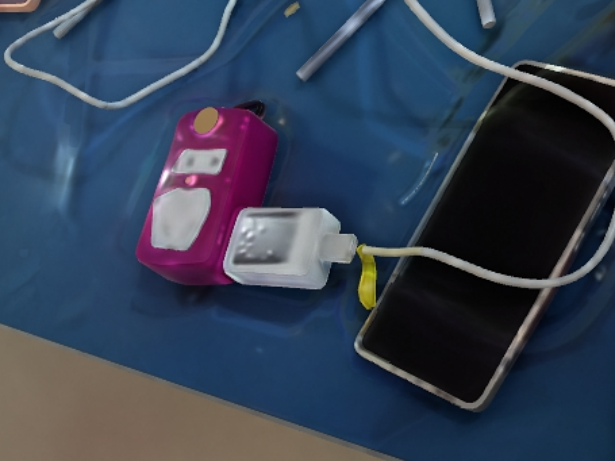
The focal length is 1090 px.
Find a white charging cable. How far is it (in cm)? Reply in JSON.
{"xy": [465, 52], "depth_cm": 53.0}
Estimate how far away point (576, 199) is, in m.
0.495
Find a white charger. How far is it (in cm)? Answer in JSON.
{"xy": [311, 237], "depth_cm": 55.3}
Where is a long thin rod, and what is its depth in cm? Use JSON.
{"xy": [369, 4], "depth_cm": 61.3}
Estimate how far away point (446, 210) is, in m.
0.533
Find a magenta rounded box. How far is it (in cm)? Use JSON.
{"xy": [206, 169], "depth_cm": 60.3}
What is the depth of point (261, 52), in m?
0.659
